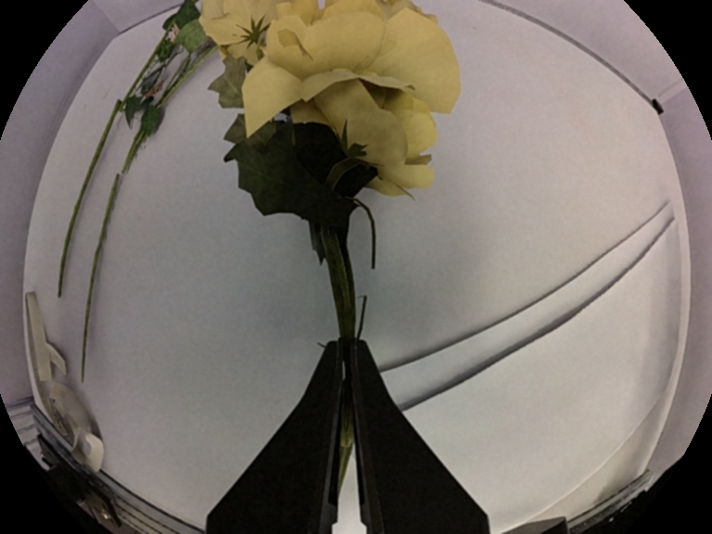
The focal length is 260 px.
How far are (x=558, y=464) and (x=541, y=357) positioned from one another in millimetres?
140

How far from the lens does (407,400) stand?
0.522 feet

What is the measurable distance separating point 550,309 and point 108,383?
1.347ft

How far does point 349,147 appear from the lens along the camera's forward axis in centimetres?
8.1

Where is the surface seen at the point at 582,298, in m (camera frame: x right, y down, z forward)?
(0.196, 0.027, 0.164)

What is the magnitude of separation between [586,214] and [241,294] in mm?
300

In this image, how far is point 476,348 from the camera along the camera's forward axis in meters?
0.161

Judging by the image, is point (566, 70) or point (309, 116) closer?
point (309, 116)

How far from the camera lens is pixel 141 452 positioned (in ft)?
0.498

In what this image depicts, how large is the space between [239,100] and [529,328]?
243 millimetres

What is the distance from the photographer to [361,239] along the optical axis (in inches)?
6.63

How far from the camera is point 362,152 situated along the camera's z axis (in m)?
0.081

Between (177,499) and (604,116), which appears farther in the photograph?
(604,116)

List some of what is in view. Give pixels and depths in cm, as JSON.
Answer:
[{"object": "pale pink flowers", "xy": [188, 27], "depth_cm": 14.0}, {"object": "yellow flowers", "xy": [371, 73], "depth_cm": 6.3}]

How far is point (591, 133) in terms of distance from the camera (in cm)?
18.0

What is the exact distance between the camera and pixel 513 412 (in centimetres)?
15.5

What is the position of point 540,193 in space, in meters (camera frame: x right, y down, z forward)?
(0.154, -0.061, 0.172)

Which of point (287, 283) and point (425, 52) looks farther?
point (287, 283)
